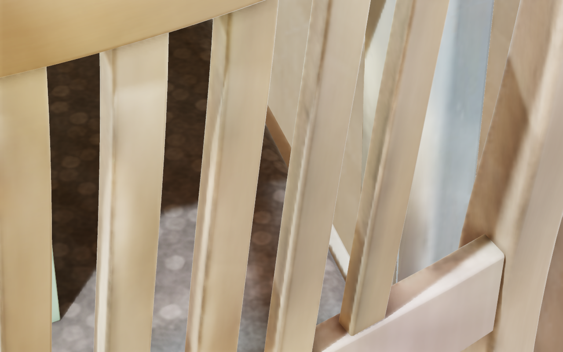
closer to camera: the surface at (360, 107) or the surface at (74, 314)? the surface at (74, 314)
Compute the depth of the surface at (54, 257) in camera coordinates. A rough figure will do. 107 centimetres
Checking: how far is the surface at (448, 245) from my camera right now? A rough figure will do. 107 centimetres
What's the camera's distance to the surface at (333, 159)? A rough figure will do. 77 centimetres
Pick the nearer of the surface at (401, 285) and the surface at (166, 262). the surface at (401, 285)
